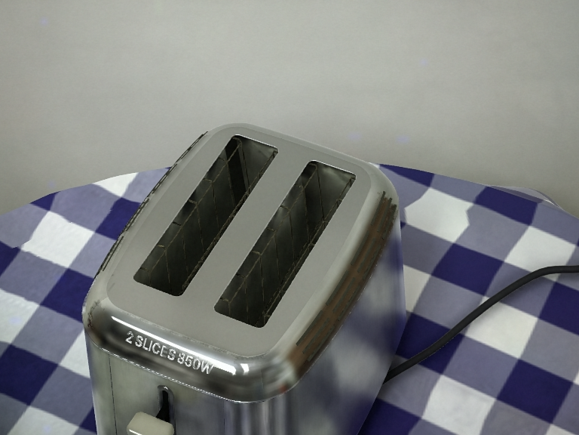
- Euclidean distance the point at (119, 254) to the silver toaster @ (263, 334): 11.2 cm
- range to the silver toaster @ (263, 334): 87.2 cm
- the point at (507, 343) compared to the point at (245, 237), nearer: The point at (245, 237)
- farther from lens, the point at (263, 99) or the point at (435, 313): The point at (263, 99)
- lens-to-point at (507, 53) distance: 125.5 cm
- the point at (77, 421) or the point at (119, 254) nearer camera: The point at (119, 254)
